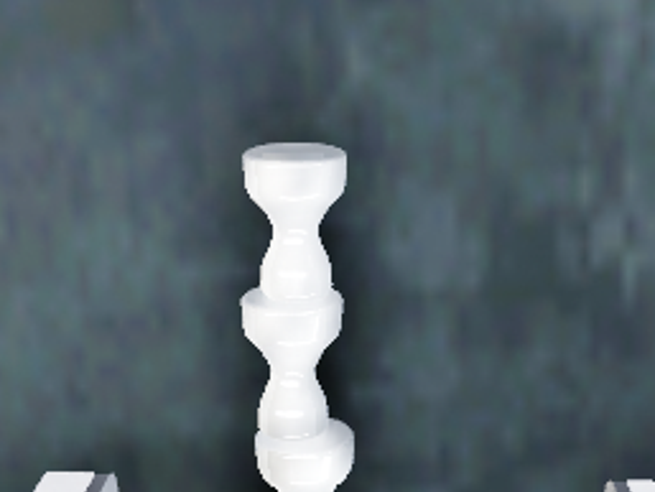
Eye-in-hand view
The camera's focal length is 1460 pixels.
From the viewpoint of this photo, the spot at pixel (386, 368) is 0.167 m away.
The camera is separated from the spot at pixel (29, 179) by 0.163 m.
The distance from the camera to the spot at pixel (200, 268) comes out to 0.165 m.
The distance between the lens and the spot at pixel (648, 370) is 0.166 m.
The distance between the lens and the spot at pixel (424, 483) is 0.170 m.
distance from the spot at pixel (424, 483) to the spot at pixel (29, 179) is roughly 0.057 m
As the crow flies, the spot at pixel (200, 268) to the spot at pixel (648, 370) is 0.052 m.
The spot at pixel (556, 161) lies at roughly 0.161 m from the camera.
